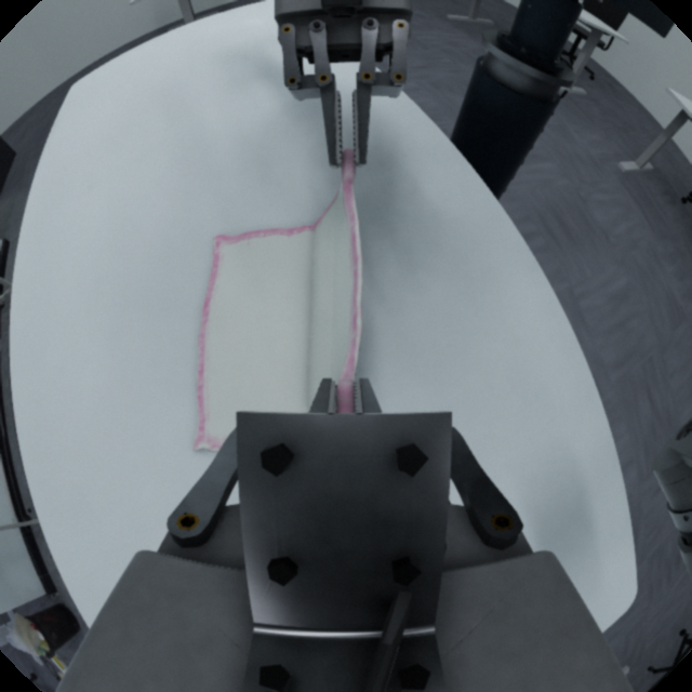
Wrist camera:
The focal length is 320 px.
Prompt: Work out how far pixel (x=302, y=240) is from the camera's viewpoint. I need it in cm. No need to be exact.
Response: 31 centimeters from the camera.

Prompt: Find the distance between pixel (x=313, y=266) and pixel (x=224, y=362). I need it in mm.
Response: 125 millimeters

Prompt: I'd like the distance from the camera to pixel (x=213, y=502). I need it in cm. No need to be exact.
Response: Its depth is about 7 centimeters.

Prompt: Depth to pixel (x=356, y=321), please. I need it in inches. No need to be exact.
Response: Somewhere near 7 inches.

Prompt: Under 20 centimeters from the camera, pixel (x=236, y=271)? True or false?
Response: false

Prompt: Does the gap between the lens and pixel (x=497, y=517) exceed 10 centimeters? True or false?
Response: false

